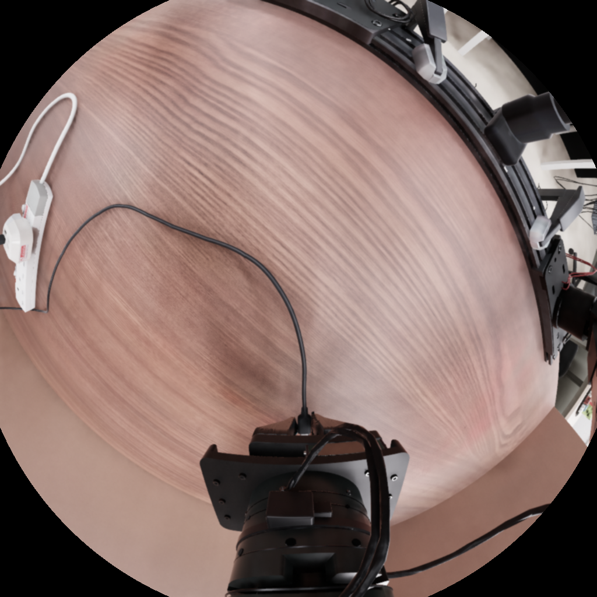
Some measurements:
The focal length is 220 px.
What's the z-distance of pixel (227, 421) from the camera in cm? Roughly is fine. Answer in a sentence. Relative to the camera, pixel (227, 421) sits at a depth of 23 cm.
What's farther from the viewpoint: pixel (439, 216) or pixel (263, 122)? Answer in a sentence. Of pixel (439, 216) and pixel (263, 122), the more distant from the viewpoint is pixel (439, 216).
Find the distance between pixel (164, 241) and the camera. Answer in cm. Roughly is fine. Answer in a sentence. In camera coordinates, pixel (164, 241) has a depth of 17 cm.
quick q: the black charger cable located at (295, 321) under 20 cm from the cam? yes
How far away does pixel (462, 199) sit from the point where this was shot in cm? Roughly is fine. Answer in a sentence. Pixel (462, 199) is at a depth of 16 cm.
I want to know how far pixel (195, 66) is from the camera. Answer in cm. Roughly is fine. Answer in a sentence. The z-distance from the camera to pixel (195, 66) is 11 cm.
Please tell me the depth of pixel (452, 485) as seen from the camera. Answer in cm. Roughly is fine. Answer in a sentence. From where the picture was taken, pixel (452, 485) is about 35 cm away.
